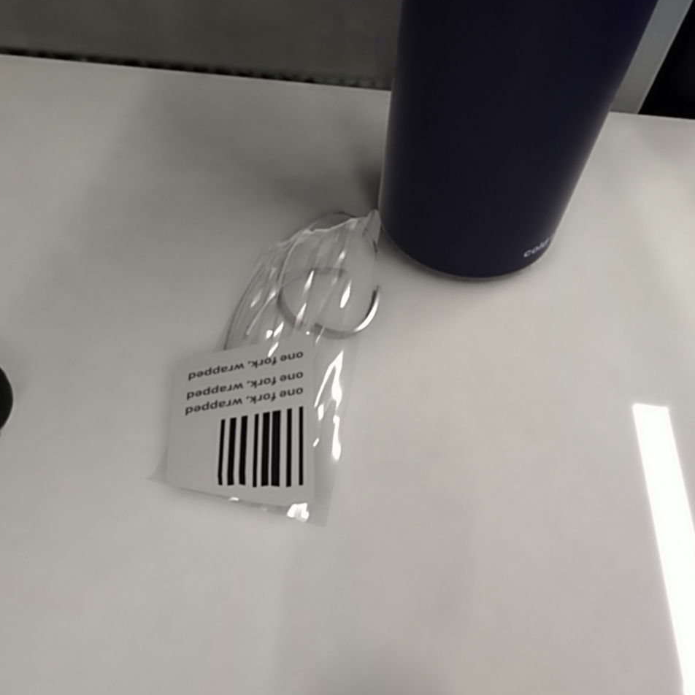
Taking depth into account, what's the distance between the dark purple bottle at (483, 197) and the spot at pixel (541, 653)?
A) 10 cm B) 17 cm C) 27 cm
B) 17 cm
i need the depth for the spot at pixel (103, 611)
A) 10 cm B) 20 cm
B) 20 cm
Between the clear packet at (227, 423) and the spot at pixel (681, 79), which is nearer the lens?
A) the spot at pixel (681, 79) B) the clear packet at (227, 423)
B) the clear packet at (227, 423)
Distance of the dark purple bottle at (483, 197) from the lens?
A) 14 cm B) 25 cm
B) 25 cm
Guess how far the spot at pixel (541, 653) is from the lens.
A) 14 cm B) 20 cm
B) 20 cm
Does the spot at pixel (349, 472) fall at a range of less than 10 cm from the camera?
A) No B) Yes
A) No
